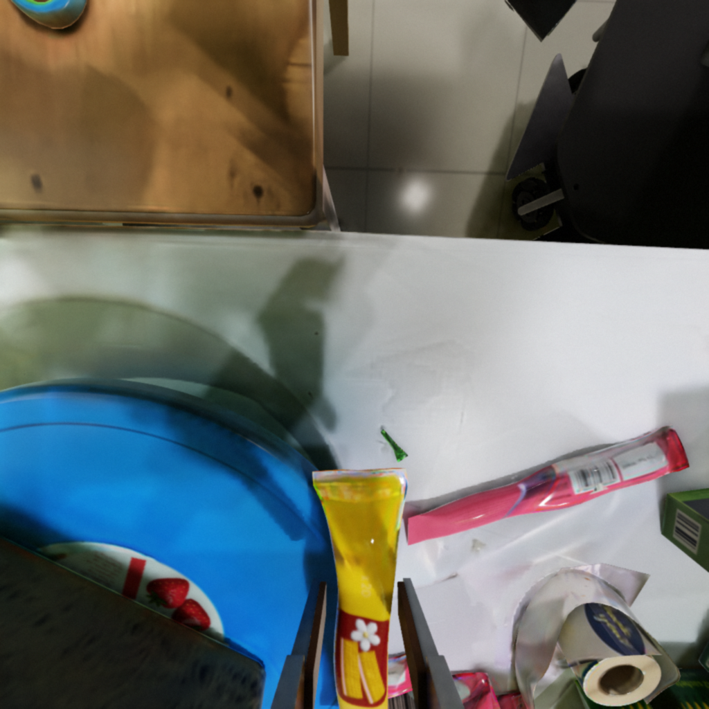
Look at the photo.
| point 199,578 to the pink snack bar at 606,469 straight line | 281 millimetres |
| measured distance point 433,31 to the yellow snack bar at 370,547 | 1140 millimetres |
| larger camera distance the yellow snack bar at 370,547 or the pink snack bar at 606,469 | the pink snack bar |
| distance camera to point 545,407 | 211 millimetres |
| dist point 169,318 to point 545,407 | 273 millimetres |
| farthest of point 199,578 and point 637,487 | point 637,487 |
| point 433,31 distance to camera | 754 millimetres |
